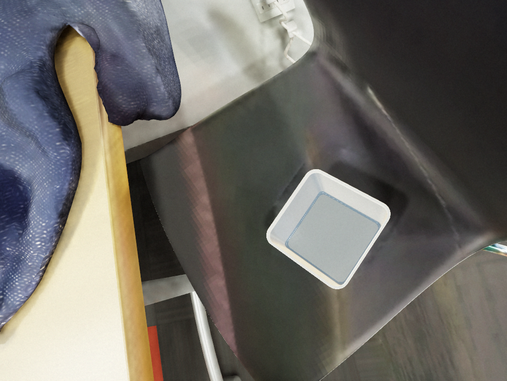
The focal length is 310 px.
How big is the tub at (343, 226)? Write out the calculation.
Physical size ≈ 13.3 cm
Edges: (288, 199), (367, 252)
Size in the image = sqrt((367 - 288)^2 + (252 - 199)^2) = 95 px
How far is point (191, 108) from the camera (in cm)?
93.0
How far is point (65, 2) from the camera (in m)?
0.30
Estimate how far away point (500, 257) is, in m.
0.78
